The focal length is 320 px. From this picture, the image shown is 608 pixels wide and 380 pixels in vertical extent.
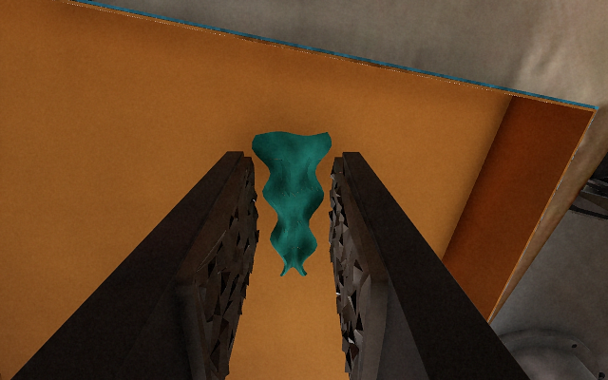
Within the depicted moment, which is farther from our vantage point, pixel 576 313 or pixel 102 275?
pixel 576 313

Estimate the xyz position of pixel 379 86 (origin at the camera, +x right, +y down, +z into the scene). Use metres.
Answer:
(0.024, -0.033, 0.103)

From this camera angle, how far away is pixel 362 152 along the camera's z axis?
0.112 meters

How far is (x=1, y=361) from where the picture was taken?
0.493 feet

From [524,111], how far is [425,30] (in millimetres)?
39

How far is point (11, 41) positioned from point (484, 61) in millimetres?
147

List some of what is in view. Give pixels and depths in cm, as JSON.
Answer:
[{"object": "teal fabric scrap", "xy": [291, 152], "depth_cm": 7.2}]

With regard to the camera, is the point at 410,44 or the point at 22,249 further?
the point at 22,249

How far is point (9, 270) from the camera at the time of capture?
13.0cm

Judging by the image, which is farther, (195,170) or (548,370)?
(548,370)

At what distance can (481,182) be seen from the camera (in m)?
0.114

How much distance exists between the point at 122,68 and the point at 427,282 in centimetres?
10.8

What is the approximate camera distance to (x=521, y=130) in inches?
3.88

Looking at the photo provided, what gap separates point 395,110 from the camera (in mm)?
106

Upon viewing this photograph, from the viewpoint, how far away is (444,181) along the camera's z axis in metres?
0.117

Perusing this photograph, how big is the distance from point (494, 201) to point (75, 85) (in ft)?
0.461

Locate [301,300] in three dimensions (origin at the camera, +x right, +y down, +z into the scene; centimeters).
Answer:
(-0.1, 4.8, 13.8)

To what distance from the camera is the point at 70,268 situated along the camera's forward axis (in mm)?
130
